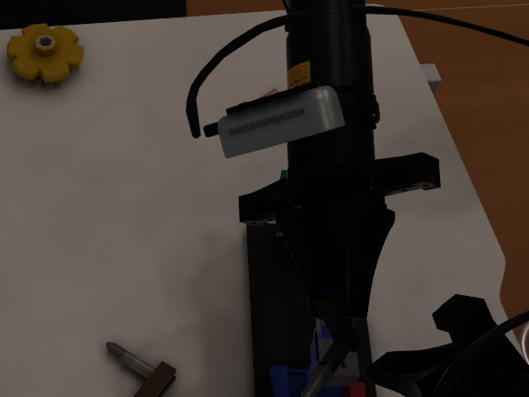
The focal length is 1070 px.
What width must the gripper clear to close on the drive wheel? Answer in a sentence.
The physical width of the drive wheel comes out to 8.6 centimetres.
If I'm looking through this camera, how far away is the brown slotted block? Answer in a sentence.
The scene depth at the brown slotted block is 97.5 centimetres.
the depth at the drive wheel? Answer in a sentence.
The picture puts the drive wheel at a depth of 121.9 centimetres.
